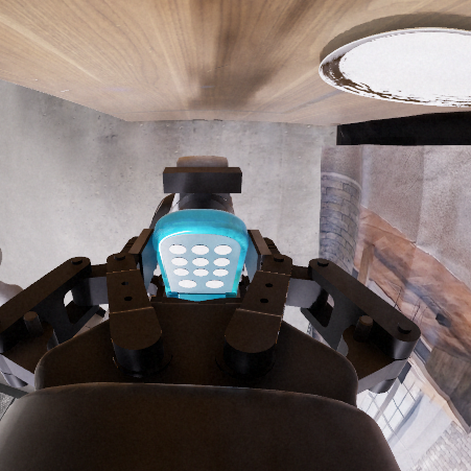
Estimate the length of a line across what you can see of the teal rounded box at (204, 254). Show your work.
Physical size ≈ 5.0 cm
Edges: (155, 254), (246, 254)
Size in the image = 246 - 155 = 91 px
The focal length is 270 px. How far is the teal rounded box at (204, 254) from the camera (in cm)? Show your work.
Distance from the camera = focal length × physical size / size in the image = 270 × 5.0 / 91 = 14.8 cm
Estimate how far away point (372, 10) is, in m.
0.122
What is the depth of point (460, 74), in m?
0.165
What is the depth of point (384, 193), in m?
0.533
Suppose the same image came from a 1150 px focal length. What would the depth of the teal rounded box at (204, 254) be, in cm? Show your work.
Distance from the camera = focal length × physical size / size in the image = 1150 × 5.0 / 91 = 63.2 cm
